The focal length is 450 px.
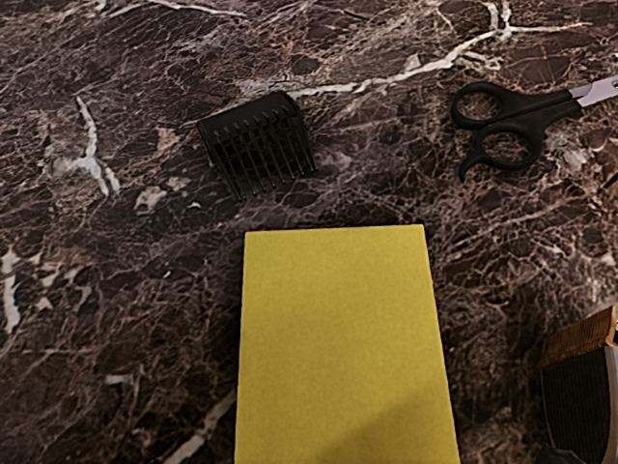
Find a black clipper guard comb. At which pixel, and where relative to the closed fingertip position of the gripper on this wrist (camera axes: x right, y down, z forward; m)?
(232, 121), offset (-0.040, -0.106, 0.125)

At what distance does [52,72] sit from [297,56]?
14.0 centimetres

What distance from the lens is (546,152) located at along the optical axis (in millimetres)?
217

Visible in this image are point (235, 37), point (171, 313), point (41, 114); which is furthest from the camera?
point (235, 37)

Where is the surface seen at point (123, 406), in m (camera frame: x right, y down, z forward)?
(-0.071, 0.067, 0.173)

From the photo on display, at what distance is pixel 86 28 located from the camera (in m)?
0.273

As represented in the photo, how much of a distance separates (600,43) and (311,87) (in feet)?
0.527

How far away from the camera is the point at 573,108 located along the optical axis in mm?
221

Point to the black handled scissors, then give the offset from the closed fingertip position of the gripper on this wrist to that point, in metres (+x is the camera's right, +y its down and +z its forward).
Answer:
[515,105], offset (0.099, -0.114, 0.127)

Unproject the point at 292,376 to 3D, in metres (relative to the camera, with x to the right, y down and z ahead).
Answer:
(-0.006, 0.047, 0.149)

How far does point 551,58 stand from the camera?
0.245 metres

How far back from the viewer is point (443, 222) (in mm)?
202

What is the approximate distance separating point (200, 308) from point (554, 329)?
0.143 meters

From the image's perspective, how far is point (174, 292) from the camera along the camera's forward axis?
0.634ft

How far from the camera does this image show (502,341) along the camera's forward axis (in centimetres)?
17.7

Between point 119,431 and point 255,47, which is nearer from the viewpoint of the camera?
point 119,431

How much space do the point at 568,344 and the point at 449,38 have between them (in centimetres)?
17.9

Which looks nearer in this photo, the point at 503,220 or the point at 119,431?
the point at 119,431

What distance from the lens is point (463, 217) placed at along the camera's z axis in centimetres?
20.3
